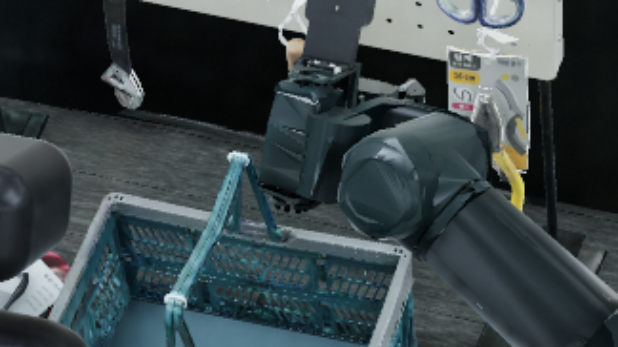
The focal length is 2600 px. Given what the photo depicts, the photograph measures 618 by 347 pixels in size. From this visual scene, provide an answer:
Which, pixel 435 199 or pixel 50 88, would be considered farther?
pixel 50 88

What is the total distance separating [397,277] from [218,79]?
361mm

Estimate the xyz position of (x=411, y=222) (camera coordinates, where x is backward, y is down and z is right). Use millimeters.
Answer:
(-1824, 34, 72)

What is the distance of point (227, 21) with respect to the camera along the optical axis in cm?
252.7

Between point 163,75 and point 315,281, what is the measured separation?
32.0 centimetres

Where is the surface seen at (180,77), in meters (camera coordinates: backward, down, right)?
(-2.615, -0.097, -0.129)

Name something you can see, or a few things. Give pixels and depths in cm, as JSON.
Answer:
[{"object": "grey blue basket", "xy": [136, 319], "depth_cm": 251.6}, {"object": "black handled wrench", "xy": [115, 14], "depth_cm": 232.1}]

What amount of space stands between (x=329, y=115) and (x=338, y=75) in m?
0.04

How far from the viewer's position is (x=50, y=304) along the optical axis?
249.6 cm

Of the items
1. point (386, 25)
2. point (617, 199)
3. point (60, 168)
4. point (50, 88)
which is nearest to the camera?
point (60, 168)

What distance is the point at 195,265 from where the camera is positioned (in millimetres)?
2226

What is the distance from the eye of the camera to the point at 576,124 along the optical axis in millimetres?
2455

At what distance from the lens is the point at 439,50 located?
234.5 centimetres

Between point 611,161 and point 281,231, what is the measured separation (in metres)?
0.33

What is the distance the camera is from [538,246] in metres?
1.82

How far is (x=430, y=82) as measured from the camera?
248.9 cm

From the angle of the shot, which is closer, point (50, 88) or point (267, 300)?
point (267, 300)

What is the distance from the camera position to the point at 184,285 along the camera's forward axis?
221.3 centimetres
